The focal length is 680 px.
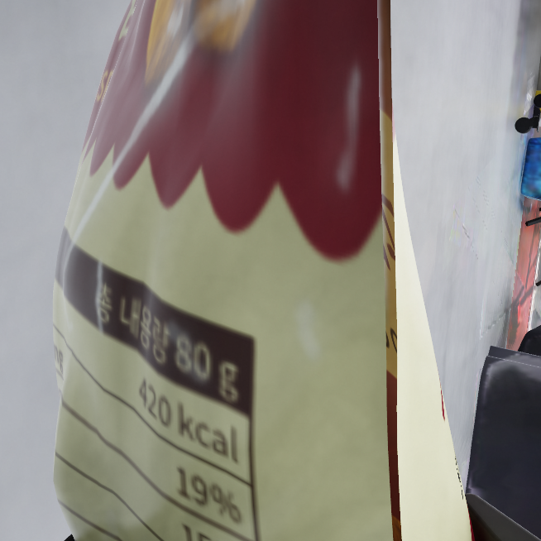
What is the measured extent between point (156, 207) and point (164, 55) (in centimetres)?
1.1

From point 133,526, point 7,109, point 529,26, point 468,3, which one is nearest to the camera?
point 133,526

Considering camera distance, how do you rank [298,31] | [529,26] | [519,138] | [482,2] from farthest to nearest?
[519,138]
[529,26]
[482,2]
[298,31]

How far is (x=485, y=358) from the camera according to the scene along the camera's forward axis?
1.87m

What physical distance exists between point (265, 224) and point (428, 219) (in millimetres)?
992

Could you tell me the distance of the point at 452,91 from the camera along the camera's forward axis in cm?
101.8

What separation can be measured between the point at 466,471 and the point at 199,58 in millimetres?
1995

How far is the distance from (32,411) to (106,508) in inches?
11.05

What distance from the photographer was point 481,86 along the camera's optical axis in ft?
4.00

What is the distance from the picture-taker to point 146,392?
55mm

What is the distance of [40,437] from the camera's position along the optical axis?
1.099ft

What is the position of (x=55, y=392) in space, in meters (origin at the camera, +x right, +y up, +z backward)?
(-0.106, -0.060, -0.339)

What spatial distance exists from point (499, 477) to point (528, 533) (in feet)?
6.35

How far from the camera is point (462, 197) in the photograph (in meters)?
1.21

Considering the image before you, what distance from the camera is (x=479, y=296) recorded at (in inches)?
62.43

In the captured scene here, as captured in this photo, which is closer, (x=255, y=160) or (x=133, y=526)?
(x=255, y=160)

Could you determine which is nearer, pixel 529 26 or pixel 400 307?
pixel 400 307

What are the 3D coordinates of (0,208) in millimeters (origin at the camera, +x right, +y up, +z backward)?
(-115, 27, -291)

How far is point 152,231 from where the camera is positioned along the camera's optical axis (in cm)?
5.2

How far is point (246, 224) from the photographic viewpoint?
0.04 metres

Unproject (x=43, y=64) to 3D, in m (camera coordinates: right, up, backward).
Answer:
(-0.099, 0.090, -0.300)

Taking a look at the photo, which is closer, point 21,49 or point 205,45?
point 205,45
